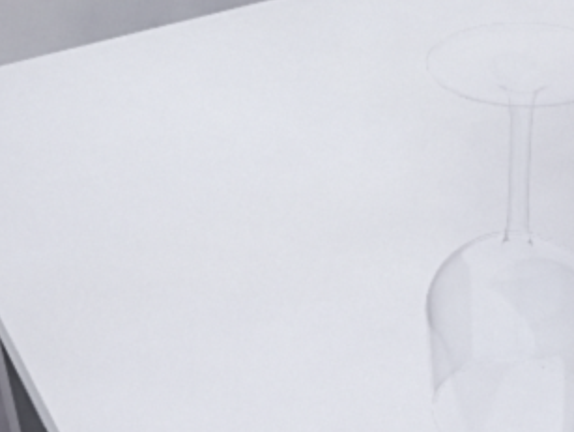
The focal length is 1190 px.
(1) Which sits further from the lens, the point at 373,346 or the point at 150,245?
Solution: the point at 150,245
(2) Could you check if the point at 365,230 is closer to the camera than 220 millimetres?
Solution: nope
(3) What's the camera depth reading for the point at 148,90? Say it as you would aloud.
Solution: six hundred thirty-three millimetres
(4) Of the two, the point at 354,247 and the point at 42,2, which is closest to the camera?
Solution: the point at 354,247
